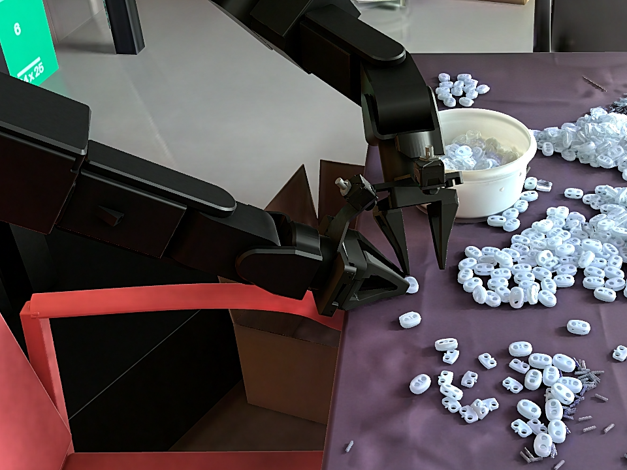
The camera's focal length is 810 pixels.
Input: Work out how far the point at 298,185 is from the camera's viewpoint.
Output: roughly 60.2 inches
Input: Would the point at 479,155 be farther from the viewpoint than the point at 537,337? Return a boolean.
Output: true
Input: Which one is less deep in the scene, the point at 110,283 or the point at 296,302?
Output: the point at 296,302
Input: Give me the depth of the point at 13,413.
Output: roughly 36.1 inches
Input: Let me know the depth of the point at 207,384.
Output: roughly 54.6 inches
